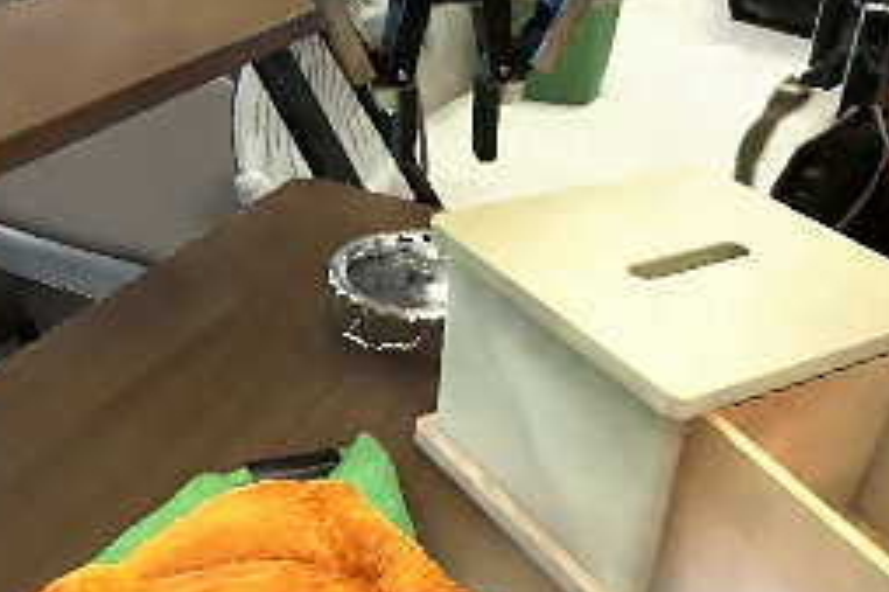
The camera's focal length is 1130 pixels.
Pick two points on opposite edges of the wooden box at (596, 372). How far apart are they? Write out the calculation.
Actual span ~ 17.8 cm
Edge pixels: (472, 497), (769, 200)
Span in the image = sqrt((769 - 472)**2 + (497 - 200)**2) = 420 px
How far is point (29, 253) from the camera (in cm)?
122.6
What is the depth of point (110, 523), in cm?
46.1
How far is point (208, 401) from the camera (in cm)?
53.8
